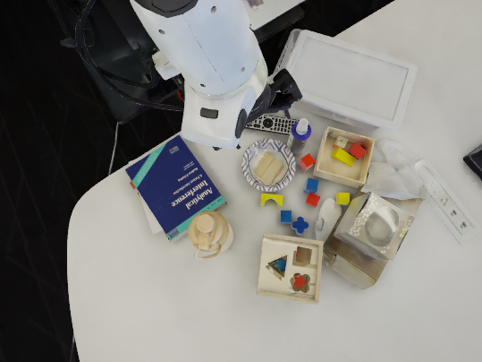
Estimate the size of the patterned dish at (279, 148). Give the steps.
True size ≈ 15.0 cm
Opposite edges: (241, 165), (295, 165)
Apparent size = 295 - 241 = 54 px
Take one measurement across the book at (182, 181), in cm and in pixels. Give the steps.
True size ≈ 17.8 cm
Opposite edges: (148, 206), (202, 168)
Apparent size = √((202 - 148)² + (206 - 168)²) = 66 px
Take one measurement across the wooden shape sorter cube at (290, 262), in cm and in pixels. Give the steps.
True size ≈ 13.9 cm
Opposite edges: (286, 300), (294, 236)
Apparent size = √((294 - 286)² + (300 - 236)²) = 64 px
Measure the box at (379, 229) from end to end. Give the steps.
True size ≈ 14.8 cm
Opposite edges: (346, 211), (402, 242)
Apparent size = √((402 - 346)² + (242 - 211)²) = 64 px
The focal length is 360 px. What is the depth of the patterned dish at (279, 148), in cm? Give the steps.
Depth = focal length × true size / apparent size = 360 × 15.0 / 54 = 100.0 cm
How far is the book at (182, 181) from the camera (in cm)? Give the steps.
Depth = focal length × true size / apparent size = 360 × 17.8 / 66 = 97.1 cm
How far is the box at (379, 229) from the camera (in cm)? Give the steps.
Depth = focal length × true size / apparent size = 360 × 14.8 / 64 = 83.2 cm
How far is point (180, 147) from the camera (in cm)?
101.1
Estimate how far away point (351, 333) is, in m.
0.895
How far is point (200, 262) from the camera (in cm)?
96.3
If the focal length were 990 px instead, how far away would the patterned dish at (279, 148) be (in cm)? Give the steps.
Depth = focal length × true size / apparent size = 990 × 15.0 / 54 = 275.0 cm
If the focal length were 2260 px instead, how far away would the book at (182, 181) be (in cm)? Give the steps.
Depth = focal length × true size / apparent size = 2260 × 17.8 / 66 = 609.5 cm
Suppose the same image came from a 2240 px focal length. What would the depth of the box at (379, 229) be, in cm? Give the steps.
Depth = focal length × true size / apparent size = 2240 × 14.8 / 64 = 518.0 cm
